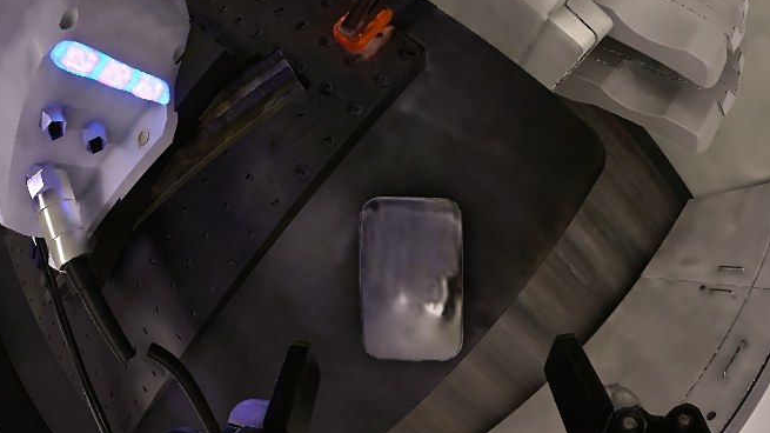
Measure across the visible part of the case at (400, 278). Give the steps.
True size ~ 5.8 cm
Opposite edges: (358, 278), (462, 278)
Size in pixels = 462 - 358 = 104 px
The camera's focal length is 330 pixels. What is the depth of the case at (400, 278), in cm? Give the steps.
Distance from the camera = focal length * true size / size in pixels = 330 * 5.8 / 104 = 18.4 cm
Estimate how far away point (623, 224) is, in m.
1.185
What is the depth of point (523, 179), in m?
0.209
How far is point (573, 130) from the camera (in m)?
0.214
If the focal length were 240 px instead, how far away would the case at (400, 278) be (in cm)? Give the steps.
Distance from the camera = focal length * true size / size in pixels = 240 * 5.8 / 104 = 13.4 cm
